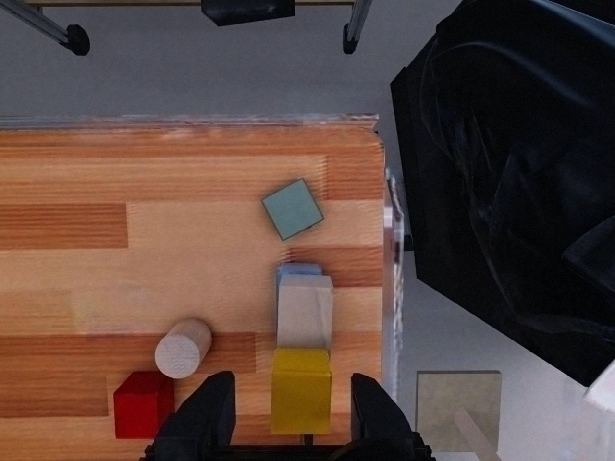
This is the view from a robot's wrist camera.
<question>Say the depth of the cylinder located at [195, 344].</question>
<answer>23.5cm from the camera.</answer>
<question>Say the depth of the green block located at [300, 213].</question>
<answer>22.9cm from the camera.</answer>
<question>Say the depth of the point at [284, 385].</question>
<answer>17.9cm from the camera.</answer>
<question>Say the depth of the yellow block located at [293, 394].</question>
<answer>17.9cm from the camera.</answer>
